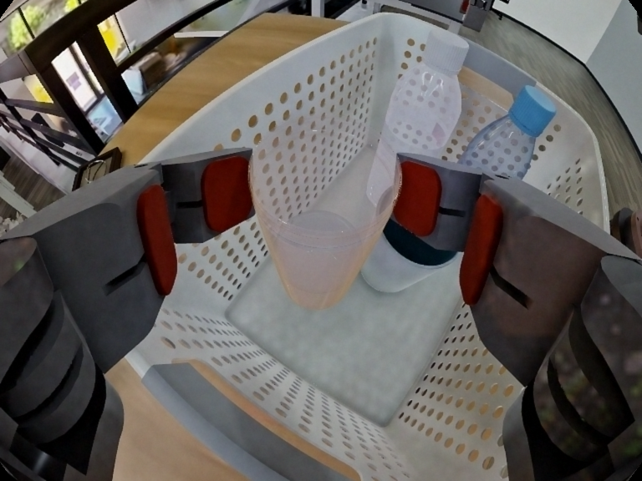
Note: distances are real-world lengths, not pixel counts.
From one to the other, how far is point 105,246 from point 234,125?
128mm

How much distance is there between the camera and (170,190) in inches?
3.70

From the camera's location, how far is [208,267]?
0.21m

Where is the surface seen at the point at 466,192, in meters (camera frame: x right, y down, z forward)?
(0.057, -0.019, 0.094)

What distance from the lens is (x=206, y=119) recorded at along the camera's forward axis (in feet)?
0.42

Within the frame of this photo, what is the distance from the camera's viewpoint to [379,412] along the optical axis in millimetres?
242

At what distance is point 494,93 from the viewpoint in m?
0.50

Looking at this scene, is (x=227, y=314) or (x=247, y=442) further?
(x=227, y=314)

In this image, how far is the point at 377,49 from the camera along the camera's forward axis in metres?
0.24

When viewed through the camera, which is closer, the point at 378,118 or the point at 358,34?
the point at 358,34

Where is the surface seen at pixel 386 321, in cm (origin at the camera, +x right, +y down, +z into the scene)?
(7.3, 9.0, 28.3)

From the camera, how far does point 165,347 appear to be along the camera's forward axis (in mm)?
99

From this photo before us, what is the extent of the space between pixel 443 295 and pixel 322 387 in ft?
0.58

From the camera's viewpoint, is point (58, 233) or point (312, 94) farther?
point (312, 94)

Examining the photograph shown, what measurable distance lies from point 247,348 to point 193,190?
168 mm

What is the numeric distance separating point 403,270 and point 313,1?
149.9cm

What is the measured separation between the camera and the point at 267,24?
0.60 metres
